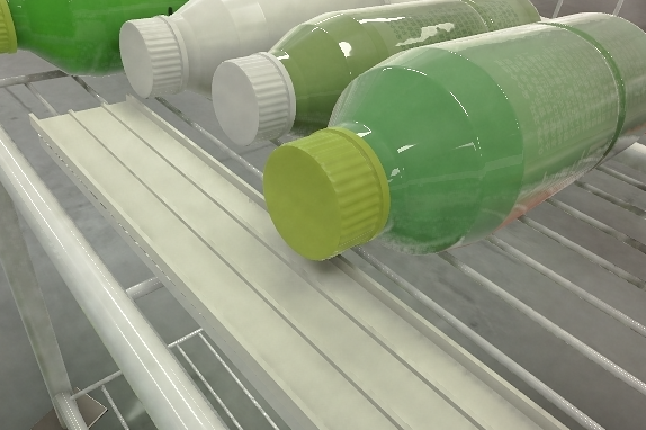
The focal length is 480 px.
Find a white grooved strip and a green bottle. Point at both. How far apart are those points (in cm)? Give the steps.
White grooved strip: at (168, 284), depth ≈ 13.4 cm
Green bottle: at (459, 121), depth ≈ 11.7 cm
Difference across the image ≈ 8.6 cm
Depth difference = 13.4 − 11.7 = 1.7 cm
Total distance = √(difference across the image² + depth difference²) = √(8.6² + 1.7²) = 8.8 cm
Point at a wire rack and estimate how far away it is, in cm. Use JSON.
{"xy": [102, 299], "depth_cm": 12.8}
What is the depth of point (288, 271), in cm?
13.6
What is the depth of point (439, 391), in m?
0.108
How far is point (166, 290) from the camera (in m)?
0.642
